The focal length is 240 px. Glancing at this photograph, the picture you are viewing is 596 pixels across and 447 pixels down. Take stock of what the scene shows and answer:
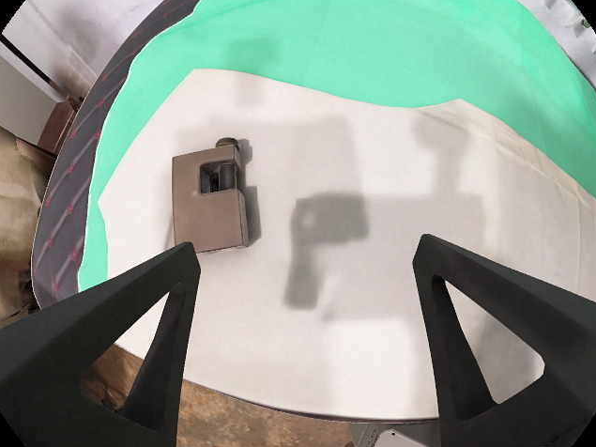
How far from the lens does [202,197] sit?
144 mm

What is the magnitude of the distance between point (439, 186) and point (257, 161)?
0.138 meters

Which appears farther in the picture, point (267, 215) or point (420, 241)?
point (267, 215)

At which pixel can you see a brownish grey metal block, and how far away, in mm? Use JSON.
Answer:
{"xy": [215, 209], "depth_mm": 142}

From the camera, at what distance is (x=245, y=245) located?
0.146 m

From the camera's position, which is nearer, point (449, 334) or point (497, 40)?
point (449, 334)

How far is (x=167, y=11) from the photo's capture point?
8.42 inches

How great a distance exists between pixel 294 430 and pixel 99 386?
1078mm

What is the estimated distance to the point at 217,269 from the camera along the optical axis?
0.506ft

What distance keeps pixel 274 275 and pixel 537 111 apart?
38.8cm

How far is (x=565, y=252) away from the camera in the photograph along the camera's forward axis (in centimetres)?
15.4

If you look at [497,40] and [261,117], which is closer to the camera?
[261,117]

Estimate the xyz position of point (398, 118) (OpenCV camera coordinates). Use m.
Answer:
(0.082, -0.085, 0.174)

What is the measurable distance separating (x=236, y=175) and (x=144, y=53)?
0.607 feet

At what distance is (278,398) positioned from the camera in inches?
5.27

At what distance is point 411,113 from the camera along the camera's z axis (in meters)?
0.175

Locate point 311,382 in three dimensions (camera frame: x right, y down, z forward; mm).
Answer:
(9, 106, 138)

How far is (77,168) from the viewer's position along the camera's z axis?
17.3cm
